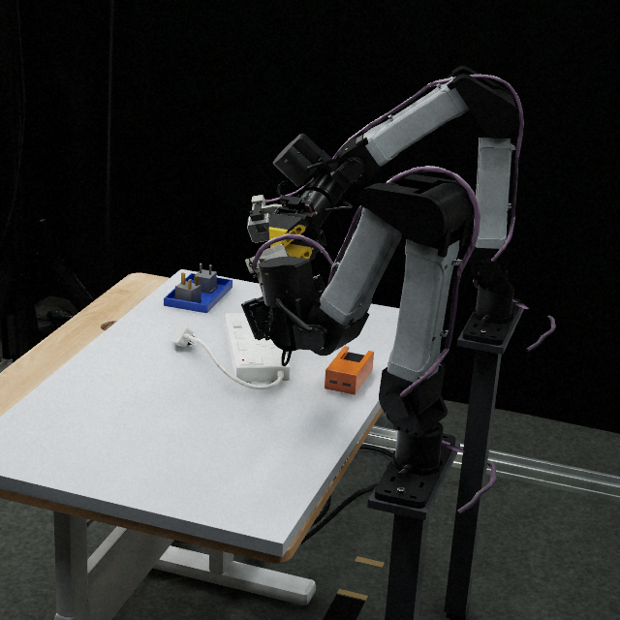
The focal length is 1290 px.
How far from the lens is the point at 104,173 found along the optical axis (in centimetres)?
346.5

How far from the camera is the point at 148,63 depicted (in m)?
3.233

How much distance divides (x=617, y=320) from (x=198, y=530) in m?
1.742

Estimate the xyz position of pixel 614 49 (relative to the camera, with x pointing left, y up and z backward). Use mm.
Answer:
(-690, 589, -2912)

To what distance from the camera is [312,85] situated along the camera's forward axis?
10.090ft

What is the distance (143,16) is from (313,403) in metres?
1.549

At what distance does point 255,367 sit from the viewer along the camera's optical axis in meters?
2.037

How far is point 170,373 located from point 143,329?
173 mm

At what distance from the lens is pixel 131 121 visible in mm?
3294

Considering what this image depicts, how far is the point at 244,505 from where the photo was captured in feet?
5.604

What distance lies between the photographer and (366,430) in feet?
6.449

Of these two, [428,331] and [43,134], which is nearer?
[428,331]

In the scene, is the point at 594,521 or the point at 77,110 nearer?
the point at 594,521

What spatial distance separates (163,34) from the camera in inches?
125.87

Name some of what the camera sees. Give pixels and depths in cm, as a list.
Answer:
- orange box [356, 368]: 202.5 cm
- white power strip [255, 354]: 207.9 cm
- tray [216, 296]: 231.4 cm

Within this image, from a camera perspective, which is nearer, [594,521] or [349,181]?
[349,181]

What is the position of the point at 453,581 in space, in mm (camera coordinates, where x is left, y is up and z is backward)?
(-278, -524, -2481)

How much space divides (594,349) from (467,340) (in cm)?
108.0
